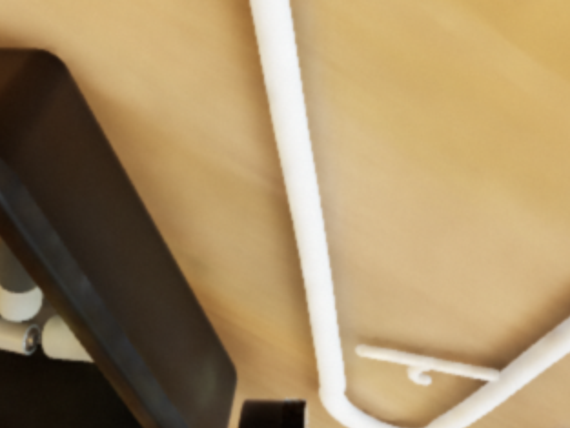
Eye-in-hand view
Give me the range from the camera to the spot at <20, 73>.
about 242 millimetres
From where the camera is, is the spot at <15, 184> the more distant one compared to the spot at <150, 390>? (Y/N)
N
Is the spot at <62, 383> more in the foreground than the spot at <110, 197>? (Y/N)
N
How far away does the spot at <119, 366> sit from the point where this was shot?
about 262 millimetres
The spot at <64, 272> and the spot at <110, 197>: distance?
about 37 millimetres
Camera distance of the spot at <64, 272>?
about 237 millimetres
